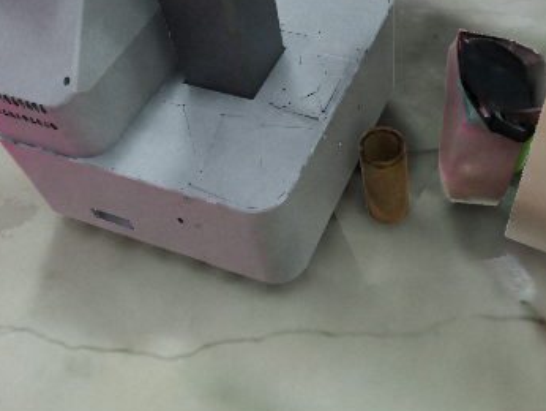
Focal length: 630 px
The brown cardboard tube seen at (393, 190): how wide?
[A] 6.9 cm [B] 4.0 cm
Answer:
A
what length is the brown cardboard tube seen at (393, 190)
[A] 101.5 cm [B] 30.7 cm [C] 55.8 cm [D] 16.9 cm
Answer:
D
Of the brown cardboard tube seen at (393, 190) and the black liner seen at (483, 79), which lies nearer to the camera?
[A] the brown cardboard tube [B] the black liner
Answer:
B
